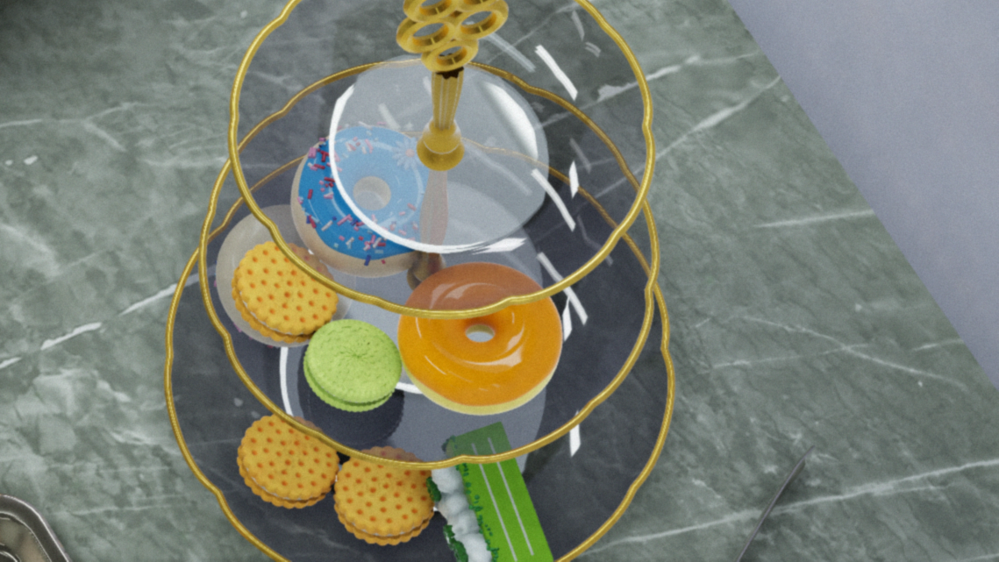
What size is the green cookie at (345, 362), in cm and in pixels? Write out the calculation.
True span ≈ 4.0 cm
Edge pixels: (308, 347), (397, 383)
Span in the image = √((397 - 308)² + (383 - 347)²) = 96 px
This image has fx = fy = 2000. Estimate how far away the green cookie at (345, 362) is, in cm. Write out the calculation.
Depth = focal length · true span / span in the image = 2000 · 4.0 / 96 = 83.3 cm
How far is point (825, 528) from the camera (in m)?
0.955
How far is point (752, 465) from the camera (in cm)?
96.9
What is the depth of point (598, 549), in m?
0.944
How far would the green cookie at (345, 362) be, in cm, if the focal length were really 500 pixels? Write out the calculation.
Depth = focal length · true span / span in the image = 500 · 4.0 / 96 = 20.8 cm
